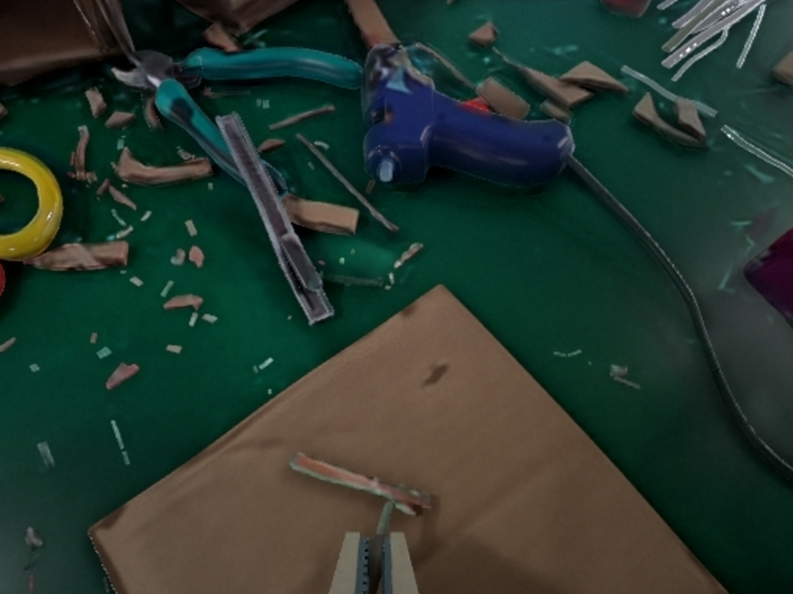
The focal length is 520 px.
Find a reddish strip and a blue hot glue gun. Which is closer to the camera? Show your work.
Reddish strip: at (357, 482), depth: about 19.9 cm
Blue hot glue gun: at (421, 141), depth: about 27.2 cm
Depths: 19.9 < 27.2
Closer to the camera: reddish strip
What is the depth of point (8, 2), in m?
0.345
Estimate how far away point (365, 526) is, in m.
0.195
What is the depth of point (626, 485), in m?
0.202
